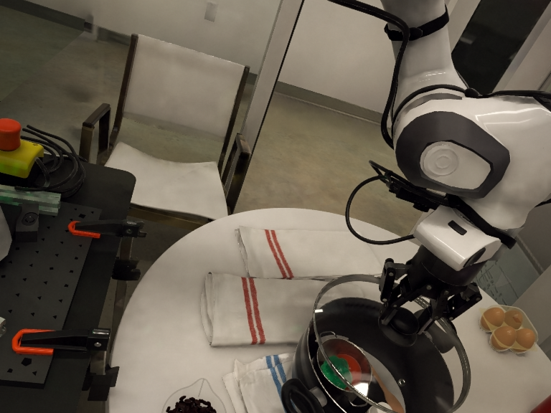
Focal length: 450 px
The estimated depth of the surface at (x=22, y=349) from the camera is 508mm.
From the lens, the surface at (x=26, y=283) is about 583mm away.
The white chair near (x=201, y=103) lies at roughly 1746mm from the camera.
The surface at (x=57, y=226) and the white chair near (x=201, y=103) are 1158mm apart.
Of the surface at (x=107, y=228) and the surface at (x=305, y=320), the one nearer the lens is the surface at (x=107, y=228).
